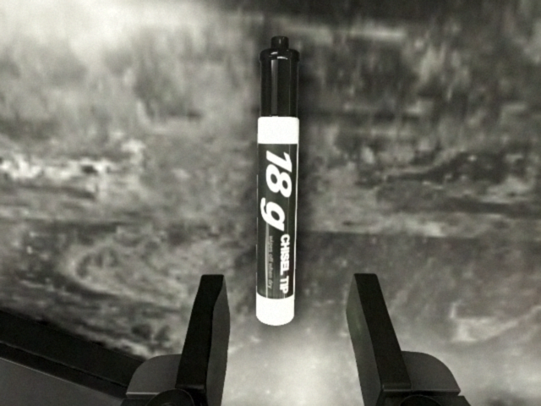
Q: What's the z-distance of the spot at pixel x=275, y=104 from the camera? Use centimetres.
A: Maybe 13.4 centimetres.
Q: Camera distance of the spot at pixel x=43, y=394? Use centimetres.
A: It's 14.5 centimetres away.
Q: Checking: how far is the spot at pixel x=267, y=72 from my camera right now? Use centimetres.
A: Roughly 13.3 centimetres from the viewpoint.
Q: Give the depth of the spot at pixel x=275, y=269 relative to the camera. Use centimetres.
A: Looks like 14.6 centimetres.
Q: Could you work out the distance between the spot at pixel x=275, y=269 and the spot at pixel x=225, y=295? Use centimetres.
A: Best guess: 4.1 centimetres.
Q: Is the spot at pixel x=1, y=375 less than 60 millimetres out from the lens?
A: no
